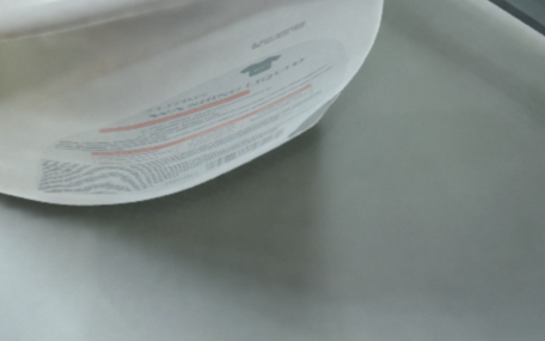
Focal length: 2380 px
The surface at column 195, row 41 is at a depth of 73.0 cm.
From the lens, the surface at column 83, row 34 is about 74.1 cm away.
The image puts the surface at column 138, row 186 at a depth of 89.4 cm.
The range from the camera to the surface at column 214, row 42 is 73.9 cm.
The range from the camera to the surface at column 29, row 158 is 85.8 cm.
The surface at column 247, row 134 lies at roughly 87.3 cm from the camera.
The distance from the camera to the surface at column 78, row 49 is 74.7 cm.
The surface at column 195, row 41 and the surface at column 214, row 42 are 1.0 cm apart.
